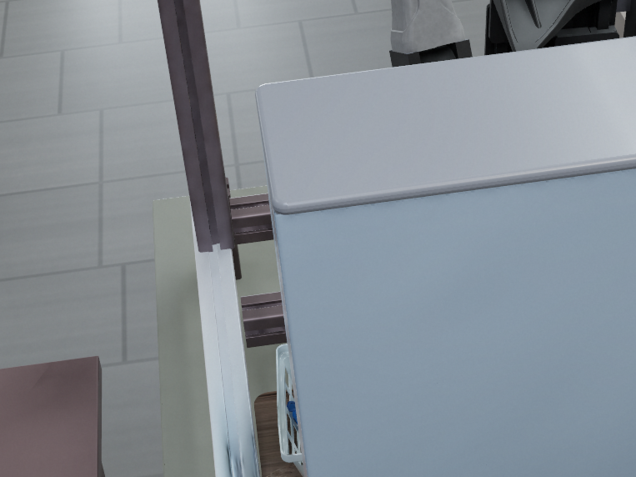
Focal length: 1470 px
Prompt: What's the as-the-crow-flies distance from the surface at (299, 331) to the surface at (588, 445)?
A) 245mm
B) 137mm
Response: A

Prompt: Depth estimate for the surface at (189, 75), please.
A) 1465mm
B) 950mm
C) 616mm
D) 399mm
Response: A

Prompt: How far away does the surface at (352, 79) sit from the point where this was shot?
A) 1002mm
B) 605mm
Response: A

